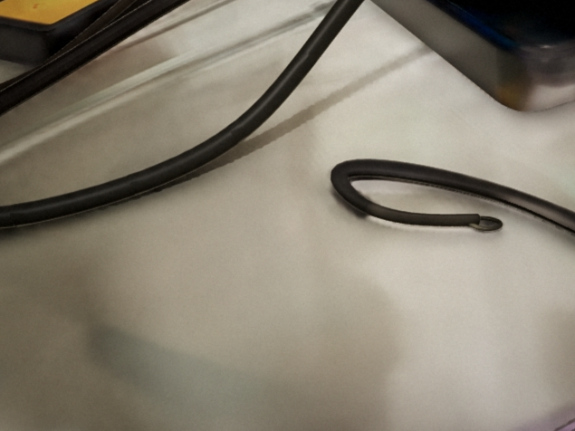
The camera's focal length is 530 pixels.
(1) For this image, is the black cord at (217, 140) less than 10 cm away from the camera? True or false?
Solution: false
(2) quick check: the surface at (199, 258) or the surface at (320, 158) closer to cam?
Solution: the surface at (199, 258)
(3) In this photo, does the surface at (484, 215) lie less than 8.2 cm from the point the shot was taken from? True or false?
Solution: false
(4) Between the surface at (520, 246) and the surface at (130, 113), which is nearer the lens?
Solution: the surface at (520, 246)
